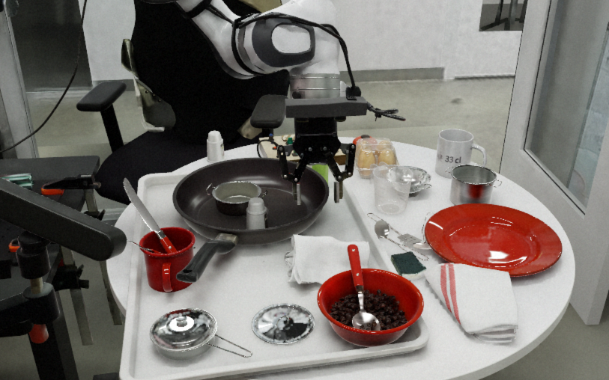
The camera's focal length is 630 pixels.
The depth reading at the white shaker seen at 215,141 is 1.51 metres.
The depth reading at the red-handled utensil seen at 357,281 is 1.00 metres.
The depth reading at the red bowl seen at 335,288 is 1.01 metres.
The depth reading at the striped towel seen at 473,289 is 1.01 metres.
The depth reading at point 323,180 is 1.31 metres.
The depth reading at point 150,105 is 2.25 metres.
